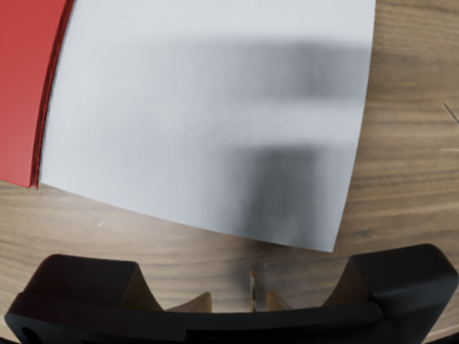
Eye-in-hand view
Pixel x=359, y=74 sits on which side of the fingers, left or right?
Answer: Easy: right.
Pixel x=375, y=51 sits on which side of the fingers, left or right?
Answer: Easy: right.
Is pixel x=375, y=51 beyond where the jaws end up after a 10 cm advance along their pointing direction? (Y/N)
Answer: N
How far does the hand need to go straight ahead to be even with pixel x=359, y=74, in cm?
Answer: 2.6 cm along the approach axis.
